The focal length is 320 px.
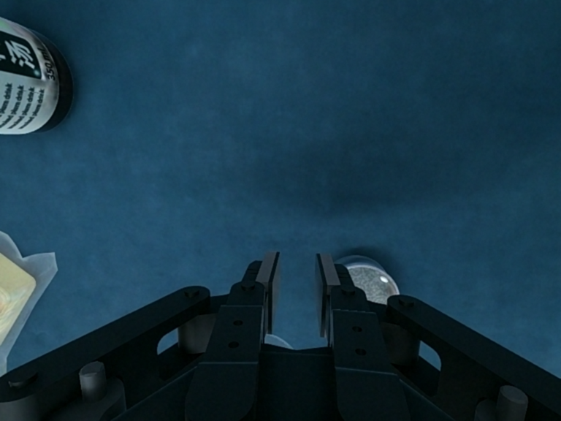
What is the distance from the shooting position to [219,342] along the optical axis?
0.075 m

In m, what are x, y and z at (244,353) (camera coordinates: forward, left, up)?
(0.071, 0.008, -0.032)

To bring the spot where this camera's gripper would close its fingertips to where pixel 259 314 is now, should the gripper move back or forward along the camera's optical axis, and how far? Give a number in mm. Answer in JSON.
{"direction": "back", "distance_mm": 64}

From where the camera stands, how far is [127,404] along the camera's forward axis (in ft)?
0.280

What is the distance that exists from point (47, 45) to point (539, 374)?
270 mm

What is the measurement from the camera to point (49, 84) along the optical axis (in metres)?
0.187

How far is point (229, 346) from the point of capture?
0.075 metres

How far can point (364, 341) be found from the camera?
76 mm

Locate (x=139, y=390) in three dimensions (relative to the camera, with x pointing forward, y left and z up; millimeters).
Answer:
(88, 39, -50)

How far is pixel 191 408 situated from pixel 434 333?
67 millimetres

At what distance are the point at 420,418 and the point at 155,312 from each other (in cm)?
7.4

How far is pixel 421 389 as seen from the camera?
0.094 metres

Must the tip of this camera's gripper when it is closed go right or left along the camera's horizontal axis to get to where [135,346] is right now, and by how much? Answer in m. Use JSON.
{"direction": "left", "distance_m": 0.047}

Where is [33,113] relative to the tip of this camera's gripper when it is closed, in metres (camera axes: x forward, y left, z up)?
(0.034, 0.151, 0.088)

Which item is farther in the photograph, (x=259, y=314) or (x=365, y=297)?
(x=365, y=297)

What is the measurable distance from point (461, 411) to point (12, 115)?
23.7 centimetres

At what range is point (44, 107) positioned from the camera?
0.190 metres

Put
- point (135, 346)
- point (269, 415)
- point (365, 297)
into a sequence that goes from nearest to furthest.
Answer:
point (269, 415) < point (135, 346) < point (365, 297)

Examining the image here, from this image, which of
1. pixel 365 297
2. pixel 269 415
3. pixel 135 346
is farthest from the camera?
pixel 365 297

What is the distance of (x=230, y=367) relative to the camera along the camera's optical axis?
2.50 inches

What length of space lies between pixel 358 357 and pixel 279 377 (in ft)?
0.060

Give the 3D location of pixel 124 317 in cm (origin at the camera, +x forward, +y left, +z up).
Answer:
(9.4, 4.6, -3.1)

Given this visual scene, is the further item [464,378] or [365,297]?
[365,297]

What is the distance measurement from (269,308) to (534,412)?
0.080 meters

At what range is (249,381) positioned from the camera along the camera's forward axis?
0.060m

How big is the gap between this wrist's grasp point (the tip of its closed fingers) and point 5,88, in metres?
0.174

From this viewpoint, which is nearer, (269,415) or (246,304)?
(269,415)
